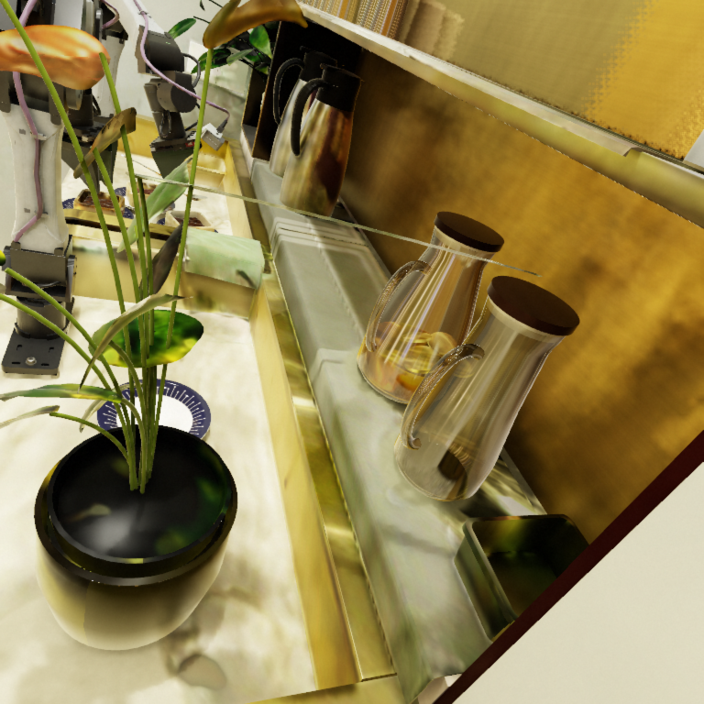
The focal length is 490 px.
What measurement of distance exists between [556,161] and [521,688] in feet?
1.821

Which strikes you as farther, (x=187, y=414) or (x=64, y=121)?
(x=187, y=414)

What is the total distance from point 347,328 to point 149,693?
1.624 ft

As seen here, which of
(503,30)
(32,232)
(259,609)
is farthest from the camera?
(503,30)

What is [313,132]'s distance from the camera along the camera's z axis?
3.296 ft

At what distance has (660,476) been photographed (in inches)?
9.52

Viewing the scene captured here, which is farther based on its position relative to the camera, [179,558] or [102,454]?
[102,454]

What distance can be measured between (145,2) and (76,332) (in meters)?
1.105

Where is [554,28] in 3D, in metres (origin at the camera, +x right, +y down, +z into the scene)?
(0.260, -0.416, 0.632)

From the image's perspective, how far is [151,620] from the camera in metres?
0.425

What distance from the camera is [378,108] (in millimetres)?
1128

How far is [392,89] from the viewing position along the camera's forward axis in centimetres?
106.5

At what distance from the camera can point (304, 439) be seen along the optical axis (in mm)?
617

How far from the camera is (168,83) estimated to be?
973 millimetres

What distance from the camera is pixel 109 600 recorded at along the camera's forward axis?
39.5 centimetres

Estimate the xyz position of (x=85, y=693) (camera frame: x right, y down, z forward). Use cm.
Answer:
(-23.7, 30.3, 43.7)

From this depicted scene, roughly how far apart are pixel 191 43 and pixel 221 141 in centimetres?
61.2

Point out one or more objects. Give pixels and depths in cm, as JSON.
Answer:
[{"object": "green cloth", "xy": [214, 246], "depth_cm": 90.9}, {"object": "potted plant", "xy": [122, 588], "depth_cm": 39.2}, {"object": "empty glass pitcher", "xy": [488, 375], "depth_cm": 44.5}, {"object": "steel thermos jug", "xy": [321, 186], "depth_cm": 105.2}]
